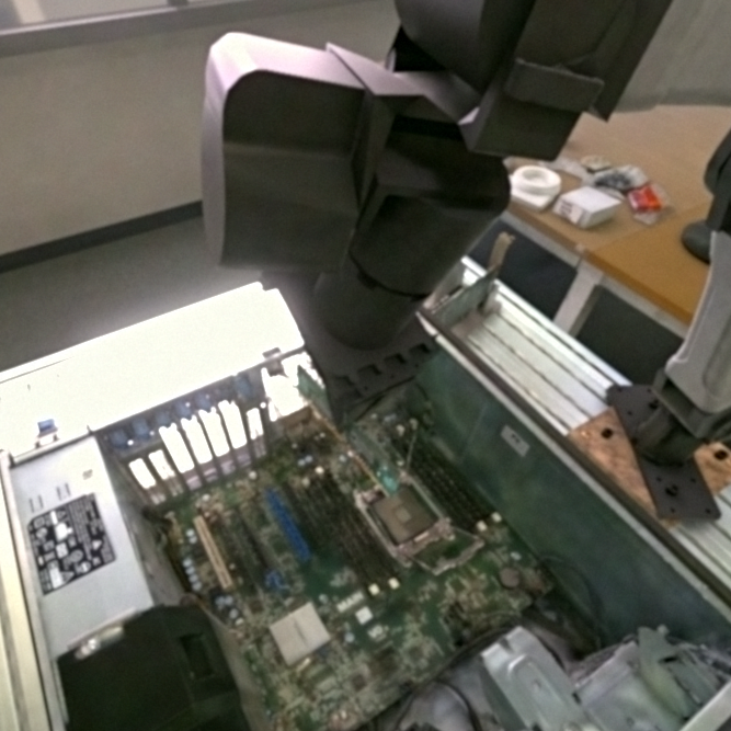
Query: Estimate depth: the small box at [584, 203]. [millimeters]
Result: about 1122 millimeters
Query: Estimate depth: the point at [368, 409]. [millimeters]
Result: about 316 millimeters
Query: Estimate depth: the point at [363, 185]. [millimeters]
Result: about 170 millimeters
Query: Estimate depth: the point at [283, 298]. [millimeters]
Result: about 276 millimeters
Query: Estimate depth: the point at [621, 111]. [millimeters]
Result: about 187 millimeters
